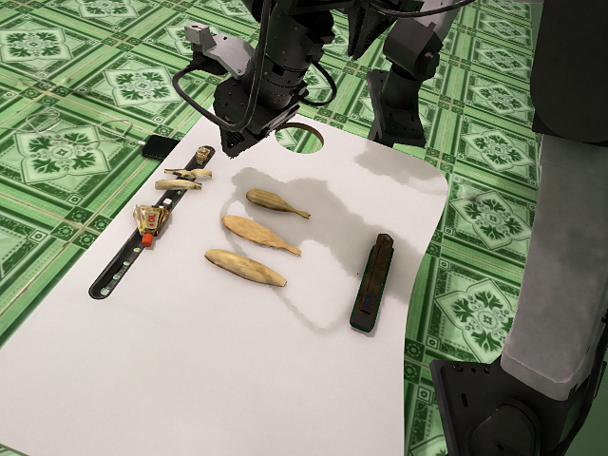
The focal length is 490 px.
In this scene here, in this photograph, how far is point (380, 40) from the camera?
1651 millimetres

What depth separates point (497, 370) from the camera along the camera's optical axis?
391mm

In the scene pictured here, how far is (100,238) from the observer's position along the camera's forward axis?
559mm

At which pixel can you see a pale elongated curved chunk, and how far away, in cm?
(164, 182), 62.3 cm

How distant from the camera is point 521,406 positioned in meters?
0.377

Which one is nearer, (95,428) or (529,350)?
(529,350)

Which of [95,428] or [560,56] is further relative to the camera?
[95,428]

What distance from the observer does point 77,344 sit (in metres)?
0.470

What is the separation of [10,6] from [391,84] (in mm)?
1108

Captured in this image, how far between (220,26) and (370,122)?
0.575 metres

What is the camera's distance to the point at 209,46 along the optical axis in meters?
0.527

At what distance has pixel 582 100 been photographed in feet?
0.849

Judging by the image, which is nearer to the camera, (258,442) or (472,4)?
(258,442)

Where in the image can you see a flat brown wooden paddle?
(235, 225)

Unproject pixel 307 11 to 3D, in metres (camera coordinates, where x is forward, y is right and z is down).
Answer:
(0.431, 0.003, -0.191)

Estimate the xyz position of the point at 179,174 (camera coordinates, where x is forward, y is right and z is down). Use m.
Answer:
(0.649, -0.167, -0.072)

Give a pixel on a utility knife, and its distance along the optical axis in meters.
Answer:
(364, 310), 0.550 meters

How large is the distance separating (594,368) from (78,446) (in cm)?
41.5

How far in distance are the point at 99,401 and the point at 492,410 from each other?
345 millimetres

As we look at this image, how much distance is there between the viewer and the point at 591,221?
29.8cm
